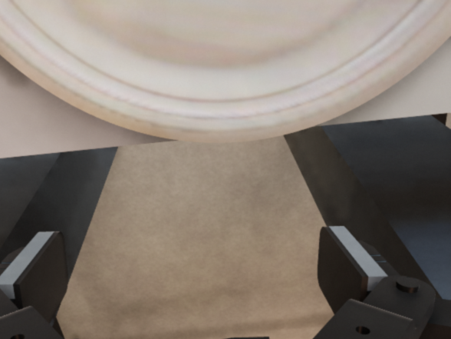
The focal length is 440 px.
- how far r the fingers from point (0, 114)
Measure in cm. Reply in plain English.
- Roughly 11.5 cm.
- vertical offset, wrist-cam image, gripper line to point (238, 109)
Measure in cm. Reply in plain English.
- Offset is 4.3 cm up.
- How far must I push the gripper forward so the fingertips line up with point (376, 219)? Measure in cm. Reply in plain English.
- About 24.0 cm along the axis.
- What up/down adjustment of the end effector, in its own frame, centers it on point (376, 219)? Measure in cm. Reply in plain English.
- Move the gripper 8.3 cm down.
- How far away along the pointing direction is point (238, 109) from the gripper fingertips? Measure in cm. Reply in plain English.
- 4.1 cm or so.
